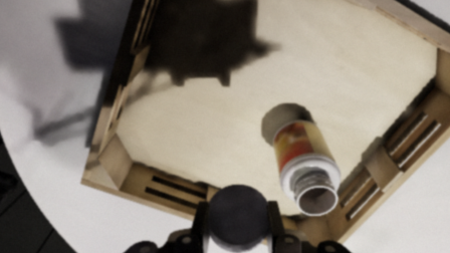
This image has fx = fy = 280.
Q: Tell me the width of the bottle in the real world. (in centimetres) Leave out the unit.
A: 5
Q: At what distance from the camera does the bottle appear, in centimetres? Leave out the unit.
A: 24
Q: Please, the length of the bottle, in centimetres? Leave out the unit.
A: 10
